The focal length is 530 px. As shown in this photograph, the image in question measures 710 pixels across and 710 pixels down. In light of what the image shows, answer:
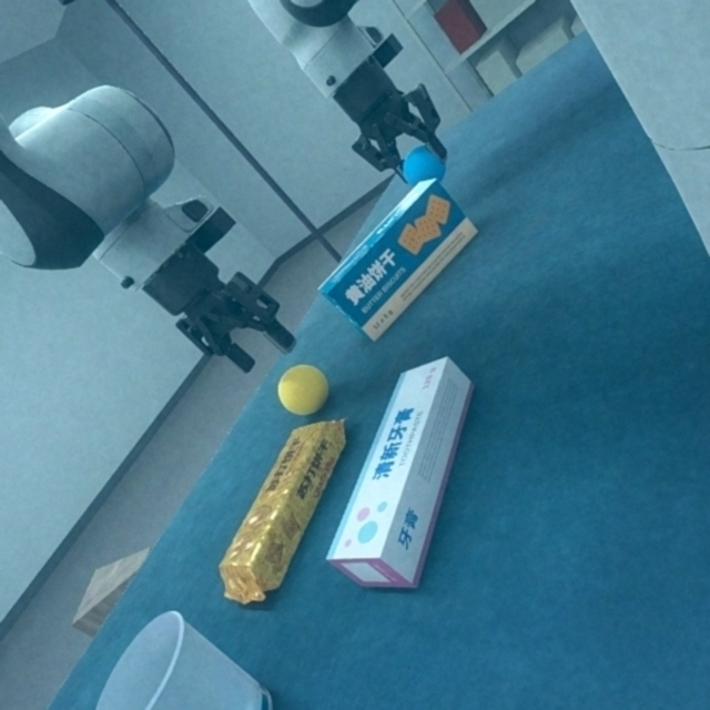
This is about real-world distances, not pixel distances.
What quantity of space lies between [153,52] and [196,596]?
1.934 metres

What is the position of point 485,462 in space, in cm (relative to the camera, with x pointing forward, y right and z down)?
(38.9, 9.6, 7.9)

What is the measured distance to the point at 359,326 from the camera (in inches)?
26.66

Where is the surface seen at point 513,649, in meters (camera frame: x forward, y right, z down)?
(0.277, 0.083, 0.154)

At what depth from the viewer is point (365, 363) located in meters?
0.662

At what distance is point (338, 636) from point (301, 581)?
3.20 inches

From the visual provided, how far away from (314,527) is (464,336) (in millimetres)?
236

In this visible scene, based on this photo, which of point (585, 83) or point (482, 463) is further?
point (585, 83)

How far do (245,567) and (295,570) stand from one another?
0.043 metres

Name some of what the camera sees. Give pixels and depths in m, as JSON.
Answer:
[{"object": "blue box", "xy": [406, 267], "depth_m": 0.679}, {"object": "blue ball", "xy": [419, 163], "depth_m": 0.747}, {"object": "gold cookie pack", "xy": [298, 475], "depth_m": 0.507}, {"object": "yellow ball", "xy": [310, 385], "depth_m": 0.633}]

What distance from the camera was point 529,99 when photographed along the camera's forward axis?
37.82 inches

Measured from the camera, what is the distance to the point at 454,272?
2.179 ft

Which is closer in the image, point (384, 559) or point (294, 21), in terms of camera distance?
point (384, 559)

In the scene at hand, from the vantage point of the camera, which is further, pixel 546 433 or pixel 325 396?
pixel 325 396

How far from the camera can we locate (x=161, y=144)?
0.468 meters

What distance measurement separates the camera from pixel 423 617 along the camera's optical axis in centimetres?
33.2

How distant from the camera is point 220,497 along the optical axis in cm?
69.2

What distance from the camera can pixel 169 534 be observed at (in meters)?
0.728
